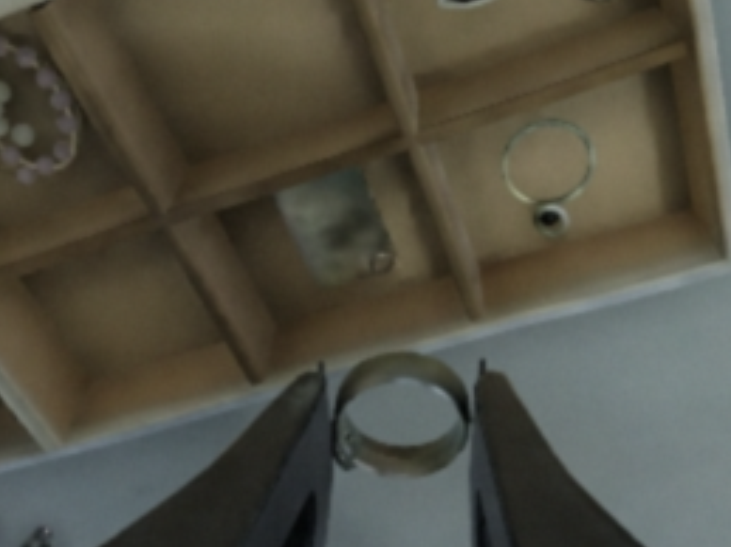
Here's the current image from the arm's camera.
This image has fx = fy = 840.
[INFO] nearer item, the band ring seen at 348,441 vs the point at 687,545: band ring seen at 348,441
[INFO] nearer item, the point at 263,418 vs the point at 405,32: point at 263,418
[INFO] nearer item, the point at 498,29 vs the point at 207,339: point at 498,29
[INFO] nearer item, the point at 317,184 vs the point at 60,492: point at 317,184
